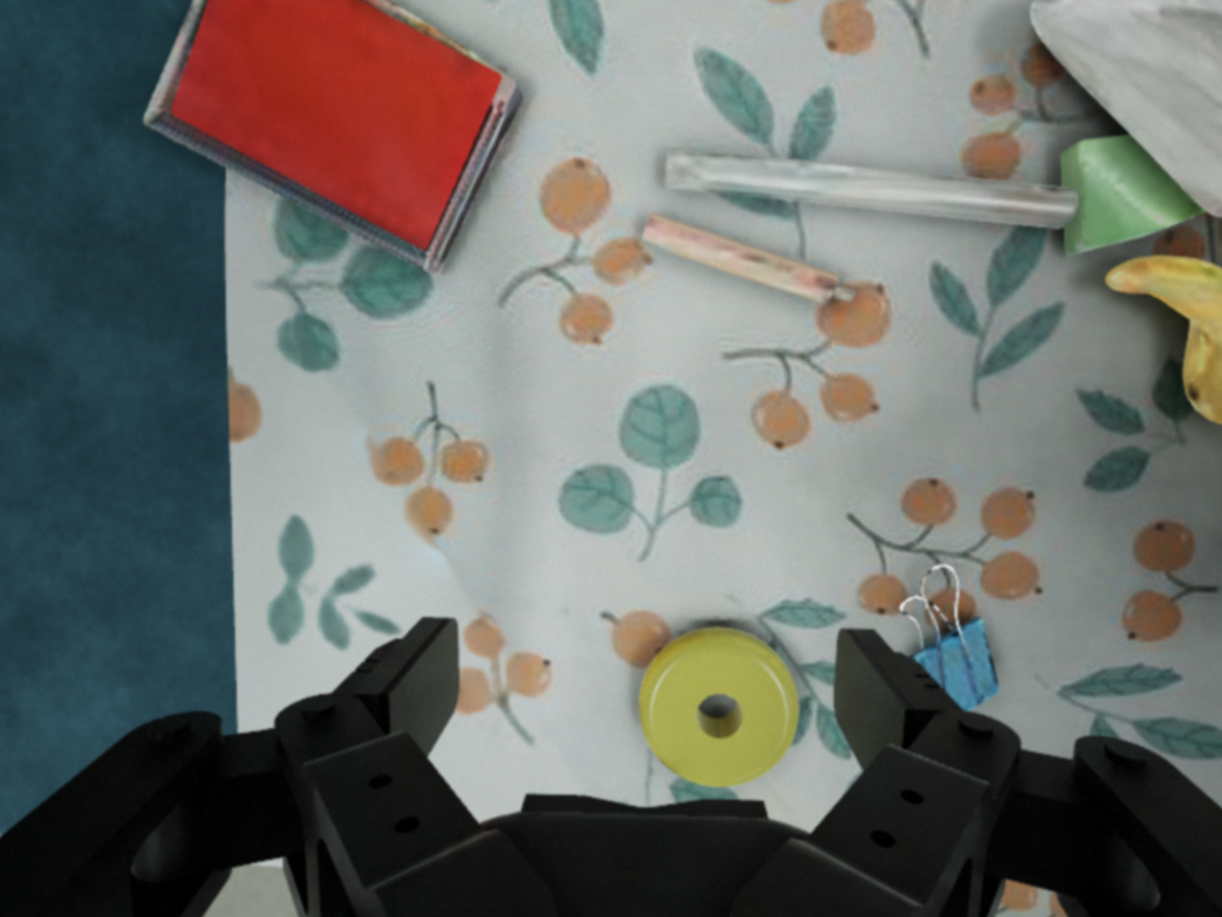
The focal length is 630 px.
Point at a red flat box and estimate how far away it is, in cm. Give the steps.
Location: (389, 109)
Opposite edges: (187, 14), (488, 170)
Apparent size = sqrt((488 - 187)^2 + (170 - 14)^2) = 339 px
True size ≈ 12.8 cm
Distance from the camera = focal length * true size / apparent size = 630 * 12.8 / 339 = 23.8 cm
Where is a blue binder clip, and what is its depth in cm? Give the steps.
Location: (962, 656)
Opposite edges: (920, 592), (982, 701)
Apparent size = sqrt((982 - 920)^2 + (701 - 592)^2) = 125 px
True size ≈ 4.8 cm
Distance from the camera = focal length * true size / apparent size = 630 * 4.8 / 125 = 24.2 cm
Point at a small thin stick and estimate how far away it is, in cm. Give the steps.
Location: (806, 285)
Opposite edges: (645, 227), (853, 296)
Apparent size = sqrt((853 - 645)^2 + (296 - 227)^2) = 219 px
True size ≈ 8.5 cm
Distance from the camera = focal length * true size / apparent size = 630 * 8.5 / 219 = 24.5 cm
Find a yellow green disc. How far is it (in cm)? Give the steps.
Location: (710, 662)
Opposite edges: (638, 707), (799, 707)
Apparent size = 799 - 638 = 161 px
True size ≈ 6.4 cm
Distance from the camera = focal length * true size / apparent size = 630 * 6.4 / 161 = 25.0 cm
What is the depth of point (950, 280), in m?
0.249
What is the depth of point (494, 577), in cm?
26.7
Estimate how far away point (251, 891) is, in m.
1.086
